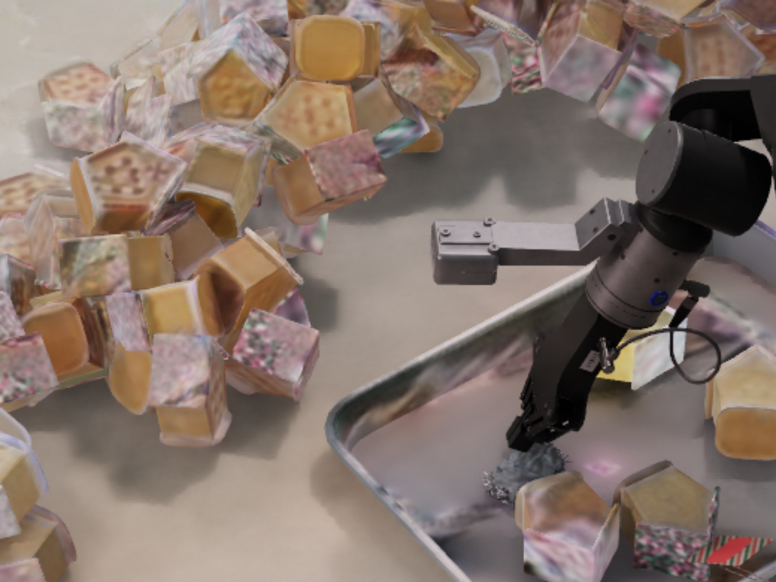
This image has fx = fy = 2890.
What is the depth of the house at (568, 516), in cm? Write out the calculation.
Actual size: about 7.9 cm
Opposite edges: (546, 580), (582, 476)
Apparent size = sqrt((582 - 546)^2 + (580 - 476)^2) = 110 px
Distance from the camera = focal length * actual size / apparent size = 2890 * 7.9 / 110 = 207.6 cm
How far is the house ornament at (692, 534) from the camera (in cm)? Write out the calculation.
Actual size: about 6.6 cm
Opposite edges: (685, 577), (702, 485)
Apparent size = sqrt((702 - 685)^2 + (577 - 485)^2) = 94 px
Distance from the camera = focal length * actual size / apparent size = 2890 * 6.6 / 94 = 202.9 cm
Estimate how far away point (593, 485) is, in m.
2.088
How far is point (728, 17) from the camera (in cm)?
244.3
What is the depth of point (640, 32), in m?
2.439
